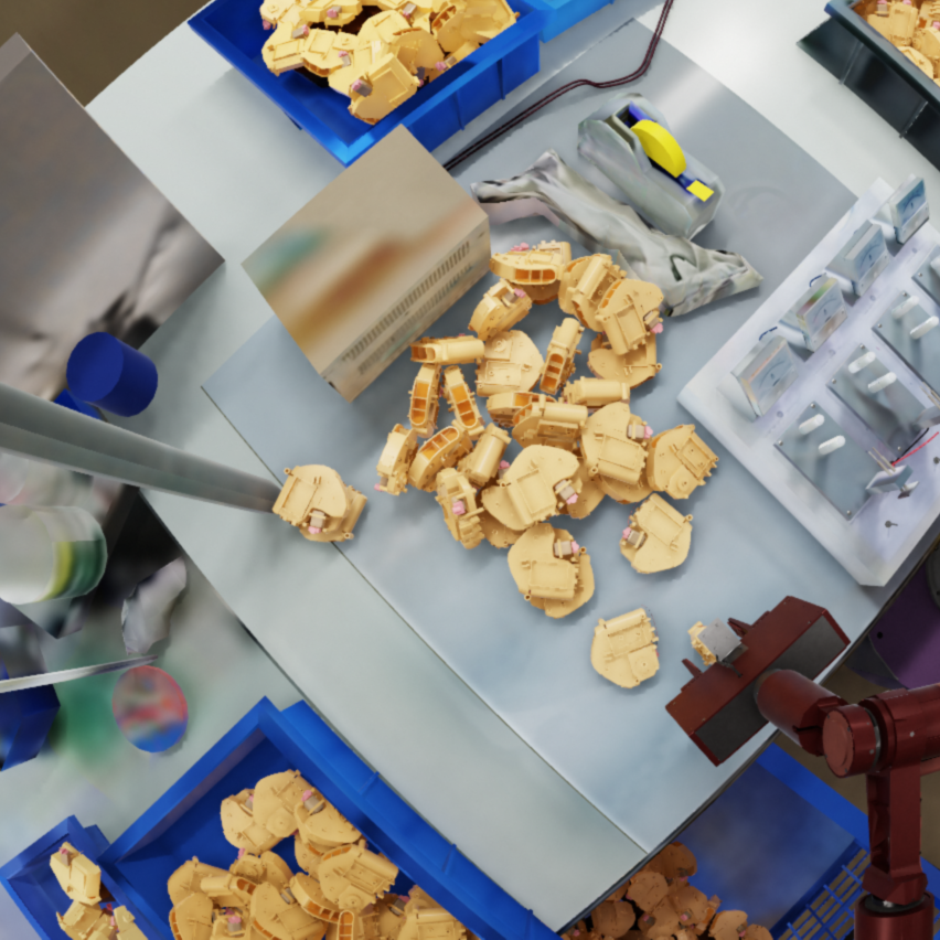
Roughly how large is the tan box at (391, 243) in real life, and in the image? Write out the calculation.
Physical span ≈ 23.7 cm
Edge pixels: (292, 336), (457, 182)
Span in pixels = sqrt((457 - 292)^2 + (336 - 182)^2) = 226 px
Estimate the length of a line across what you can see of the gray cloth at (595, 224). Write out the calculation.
Physical span ≈ 30.4 cm
Edge pixels: (503, 178), (731, 294)
Span in pixels = sqrt((731 - 503)^2 + (294 - 178)^2) = 256 px
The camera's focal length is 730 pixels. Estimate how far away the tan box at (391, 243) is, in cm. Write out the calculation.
Depth = focal length * physical span / span in pixels = 730 * 23.7 / 226 = 76.6 cm
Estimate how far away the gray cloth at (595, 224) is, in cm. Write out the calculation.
Depth = focal length * physical span / span in pixels = 730 * 30.4 / 256 = 86.7 cm
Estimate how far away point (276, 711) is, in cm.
71.5
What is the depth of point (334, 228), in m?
0.75
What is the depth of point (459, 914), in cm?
65.3
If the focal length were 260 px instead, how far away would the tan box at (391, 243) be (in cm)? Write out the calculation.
Depth = focal length * physical span / span in pixels = 260 * 23.7 / 226 = 27.3 cm
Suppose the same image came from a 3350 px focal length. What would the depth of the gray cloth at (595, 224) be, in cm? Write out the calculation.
Depth = focal length * physical span / span in pixels = 3350 * 30.4 / 256 = 397.8 cm
